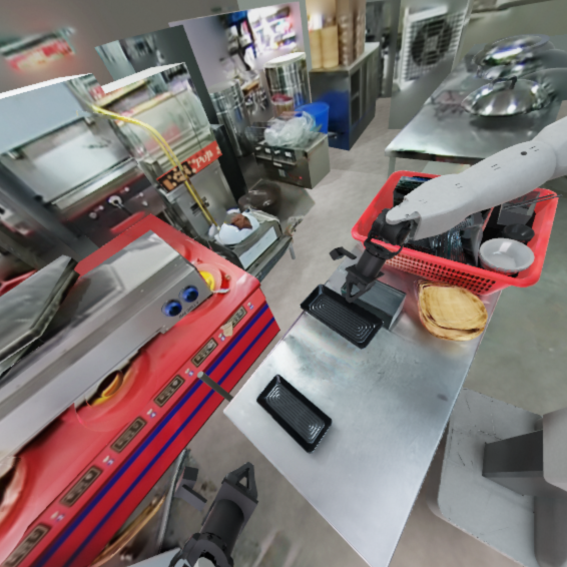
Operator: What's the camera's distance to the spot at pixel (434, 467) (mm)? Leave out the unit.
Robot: 1033
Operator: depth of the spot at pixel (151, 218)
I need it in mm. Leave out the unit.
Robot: 1484
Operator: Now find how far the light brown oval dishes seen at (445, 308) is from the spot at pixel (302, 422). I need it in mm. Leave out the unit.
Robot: 551
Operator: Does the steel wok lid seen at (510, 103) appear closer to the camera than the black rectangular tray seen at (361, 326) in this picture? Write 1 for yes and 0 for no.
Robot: 0
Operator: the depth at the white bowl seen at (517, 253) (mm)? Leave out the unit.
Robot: 686
